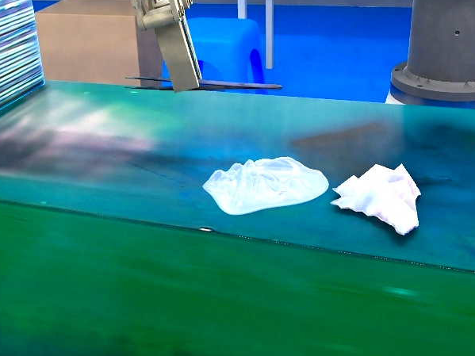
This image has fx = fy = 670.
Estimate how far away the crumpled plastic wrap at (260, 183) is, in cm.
52.3
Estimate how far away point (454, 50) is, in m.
0.730
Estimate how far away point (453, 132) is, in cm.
60.5
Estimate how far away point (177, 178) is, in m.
0.563
